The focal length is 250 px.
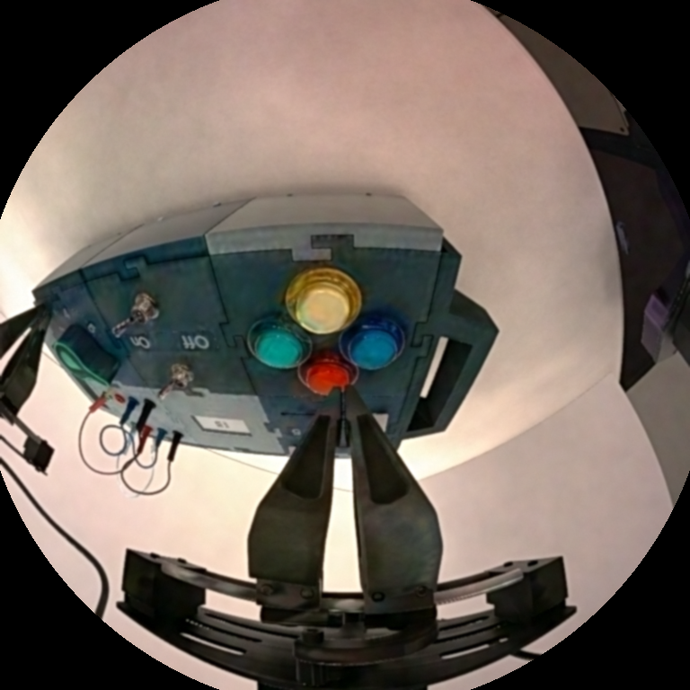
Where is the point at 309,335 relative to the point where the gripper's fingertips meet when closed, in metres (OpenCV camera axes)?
(-0.017, -0.026, 0.010)

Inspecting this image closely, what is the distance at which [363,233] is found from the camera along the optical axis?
0.091m

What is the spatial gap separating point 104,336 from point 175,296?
0.293ft

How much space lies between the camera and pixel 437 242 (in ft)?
0.303

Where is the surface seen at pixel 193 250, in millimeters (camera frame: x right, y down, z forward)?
(-66, -41, 91)

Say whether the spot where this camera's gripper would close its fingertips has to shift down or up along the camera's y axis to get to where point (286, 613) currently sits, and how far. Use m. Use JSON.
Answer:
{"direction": "down", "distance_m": 0.052}

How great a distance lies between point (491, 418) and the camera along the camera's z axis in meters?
0.359

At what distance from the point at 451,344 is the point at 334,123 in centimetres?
16.6

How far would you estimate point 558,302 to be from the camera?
7.95 inches

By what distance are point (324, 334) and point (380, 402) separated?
2.74 inches

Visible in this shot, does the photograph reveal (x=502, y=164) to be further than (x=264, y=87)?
Yes

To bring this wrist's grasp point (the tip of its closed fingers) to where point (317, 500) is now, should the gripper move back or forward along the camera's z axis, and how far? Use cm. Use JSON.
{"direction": "back", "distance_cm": 5.5}

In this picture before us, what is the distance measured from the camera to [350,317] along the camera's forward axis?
4.47 inches

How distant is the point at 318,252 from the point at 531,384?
363 mm

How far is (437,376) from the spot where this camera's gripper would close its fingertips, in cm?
10.6

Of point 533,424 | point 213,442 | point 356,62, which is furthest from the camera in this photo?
point 533,424

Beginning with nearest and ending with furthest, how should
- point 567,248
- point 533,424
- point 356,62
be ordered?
1. point 356,62
2. point 567,248
3. point 533,424

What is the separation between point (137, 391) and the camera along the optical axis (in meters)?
0.166

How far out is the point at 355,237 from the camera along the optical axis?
0.092 m

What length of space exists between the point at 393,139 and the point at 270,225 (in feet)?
0.353

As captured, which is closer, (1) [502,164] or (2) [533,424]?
(1) [502,164]

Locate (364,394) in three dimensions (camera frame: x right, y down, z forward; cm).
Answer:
(1.3, 3.2, 16.2)

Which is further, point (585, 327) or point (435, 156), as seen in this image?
point (585, 327)

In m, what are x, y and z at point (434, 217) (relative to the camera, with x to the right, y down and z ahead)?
(0.064, -0.091, 0.157)

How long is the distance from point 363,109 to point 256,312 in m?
0.139

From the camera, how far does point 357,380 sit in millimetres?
151

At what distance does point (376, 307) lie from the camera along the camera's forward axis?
4.53 inches
